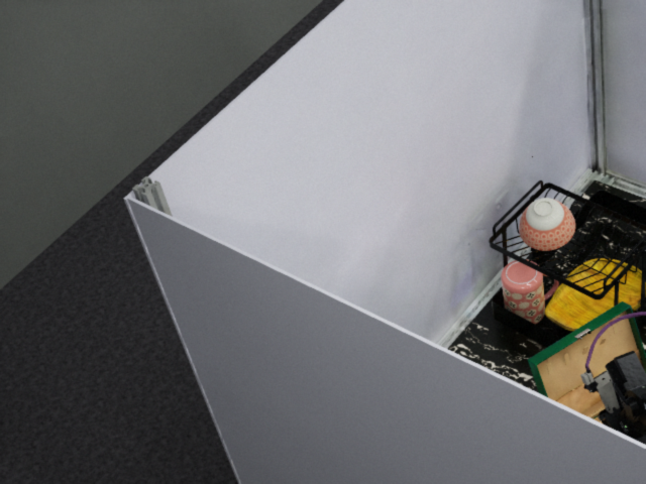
Query: How far back from point column 283, row 297 is point column 79, row 445 along the optical axis in meters?
Result: 1.98 m
Query: What depth would a depth sensor at the camera report for point column 431, row 265 in meters?
Result: 2.62 m
Query: Depth check: is point column 144, row 329 in front of point column 502, row 107 from the camera's point of view?
Result: no
Query: What distance is the black wire dish rack at column 602, row 201 from the camera at in meters?
Result: 2.88 m
Query: Depth reading at point column 601, row 310 in meters?
Result: 2.69 m
Query: Q: distance between the black wire dish rack at column 602, row 201 and point column 283, row 297 in meters?
Result: 1.36 m
